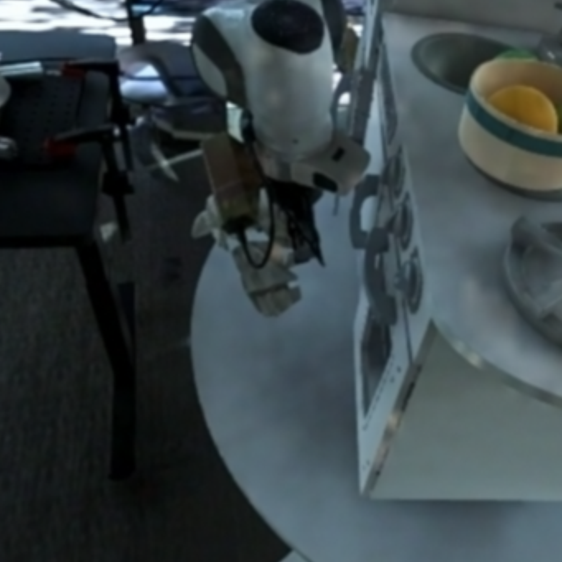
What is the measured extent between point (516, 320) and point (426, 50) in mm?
428

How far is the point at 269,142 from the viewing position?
58.5 centimetres

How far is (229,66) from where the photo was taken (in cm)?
54.9

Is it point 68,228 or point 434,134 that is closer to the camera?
point 434,134

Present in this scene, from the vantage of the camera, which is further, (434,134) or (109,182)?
(109,182)

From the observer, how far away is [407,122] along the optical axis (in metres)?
0.537

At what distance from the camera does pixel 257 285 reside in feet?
2.549

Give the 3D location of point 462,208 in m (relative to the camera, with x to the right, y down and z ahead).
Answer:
(0.156, -0.062, 0.455)

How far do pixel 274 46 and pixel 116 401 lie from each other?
123.3 cm

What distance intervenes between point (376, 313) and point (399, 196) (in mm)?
125

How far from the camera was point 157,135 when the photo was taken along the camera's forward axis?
2339 mm

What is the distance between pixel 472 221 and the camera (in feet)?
1.458

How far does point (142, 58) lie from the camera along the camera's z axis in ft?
7.381

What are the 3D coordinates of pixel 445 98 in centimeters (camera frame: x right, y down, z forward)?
(18.0, -20.1, 57.4)

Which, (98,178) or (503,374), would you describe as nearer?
(503,374)

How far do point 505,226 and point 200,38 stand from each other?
35.8 centimetres

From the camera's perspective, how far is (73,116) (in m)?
0.992
